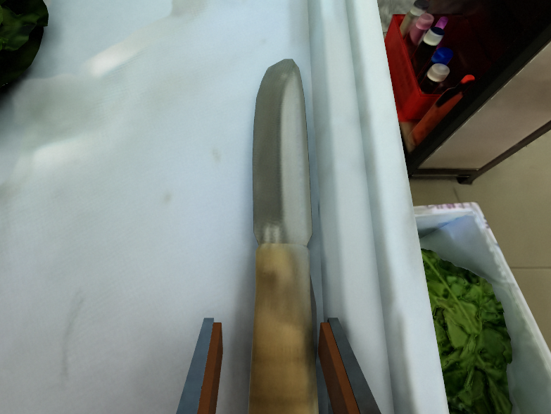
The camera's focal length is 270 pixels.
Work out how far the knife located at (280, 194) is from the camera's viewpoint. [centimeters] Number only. 13.6
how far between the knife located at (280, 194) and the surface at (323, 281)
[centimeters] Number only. 4.6
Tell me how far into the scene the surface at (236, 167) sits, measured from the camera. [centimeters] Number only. 14.7
